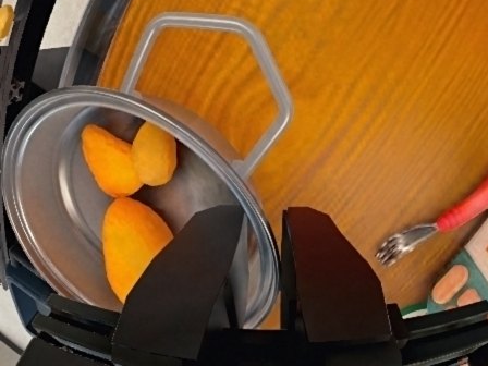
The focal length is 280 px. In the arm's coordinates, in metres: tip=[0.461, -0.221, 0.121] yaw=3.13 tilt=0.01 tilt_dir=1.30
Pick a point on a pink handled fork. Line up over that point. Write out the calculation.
Pink handled fork: at (417, 234)
Where the gripper would land: (272, 141)
Offset right in the image ~ 0.106 m
Offset up in the image ~ -0.070 m
Image right, in the arm's axes = (cos(yaw), sin(yaw)) = (cos(3.13), sin(3.13)) = (-1.000, 0.012)
Image up, in the arm's axes = (-sin(yaw), cos(yaw)) = (-0.012, -1.000)
Move = offset right * image right + offset up * image up = 0.106 * (-1.000, 0.012) + (-0.070) * (-0.012, -1.000) = (-0.105, 0.071) m
Target = tip + move = (0.461, -0.221) + (-0.105, 0.071) = (0.356, -0.150) m
Length of the move = sqrt((-0.105)**2 + 0.071**2) = 0.127 m
Lined up to begin with (within 0.02 m)? 0.127 >= 0.02, so no
